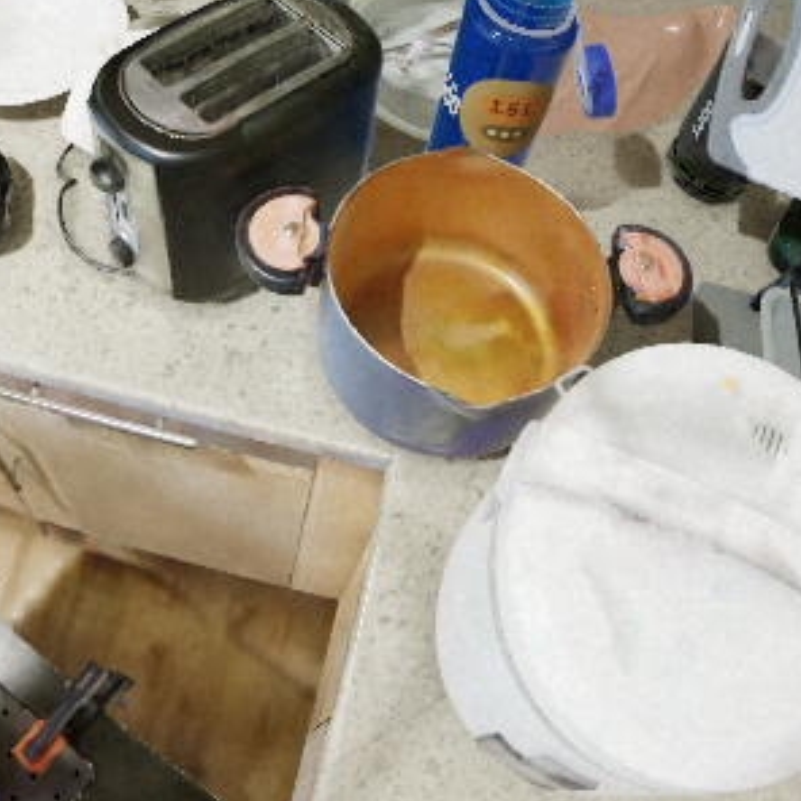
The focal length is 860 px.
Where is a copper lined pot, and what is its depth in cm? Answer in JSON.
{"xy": [423, 320], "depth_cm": 75.8}
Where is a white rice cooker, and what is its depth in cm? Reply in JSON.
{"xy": [667, 488], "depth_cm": 41.2}
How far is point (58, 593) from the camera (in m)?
1.389
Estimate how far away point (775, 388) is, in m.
0.467
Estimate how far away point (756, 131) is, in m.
0.666
